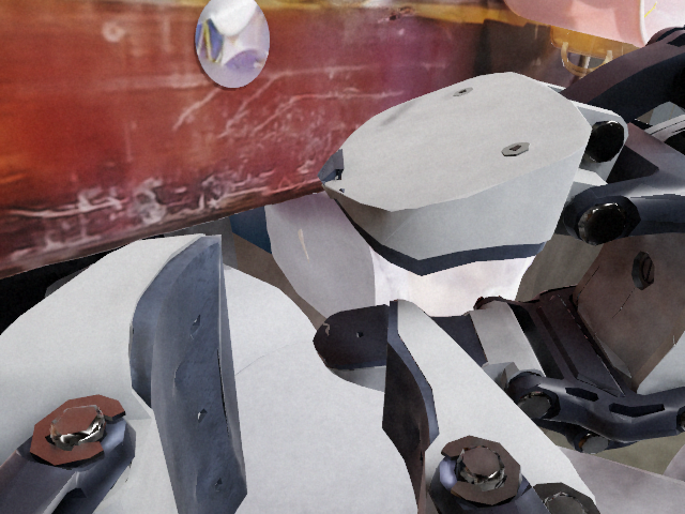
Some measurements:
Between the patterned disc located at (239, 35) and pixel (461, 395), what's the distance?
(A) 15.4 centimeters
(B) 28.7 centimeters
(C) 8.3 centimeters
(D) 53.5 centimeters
(B)
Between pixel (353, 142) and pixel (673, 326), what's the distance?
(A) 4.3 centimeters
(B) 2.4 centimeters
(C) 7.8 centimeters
(C)
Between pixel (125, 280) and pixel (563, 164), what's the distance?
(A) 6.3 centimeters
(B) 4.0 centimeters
(A)
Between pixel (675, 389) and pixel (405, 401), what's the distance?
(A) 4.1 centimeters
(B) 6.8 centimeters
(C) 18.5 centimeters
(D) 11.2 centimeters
(B)
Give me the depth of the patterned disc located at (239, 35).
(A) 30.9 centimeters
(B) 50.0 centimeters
(A)
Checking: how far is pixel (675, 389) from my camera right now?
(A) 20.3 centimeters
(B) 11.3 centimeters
(B)
